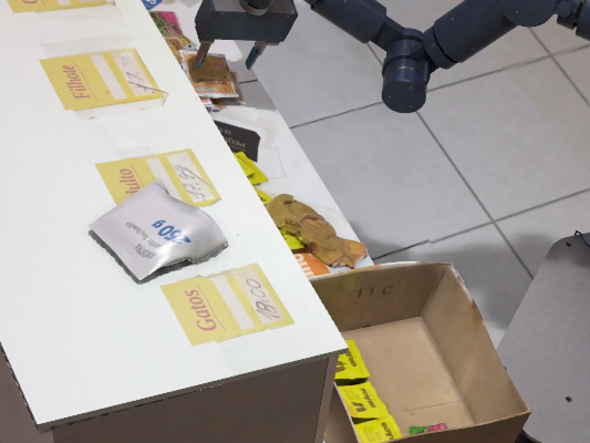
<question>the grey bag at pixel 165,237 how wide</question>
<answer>roughly 0.12 metres</answer>
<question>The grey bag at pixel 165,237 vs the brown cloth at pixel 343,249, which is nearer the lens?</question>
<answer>the grey bag</answer>
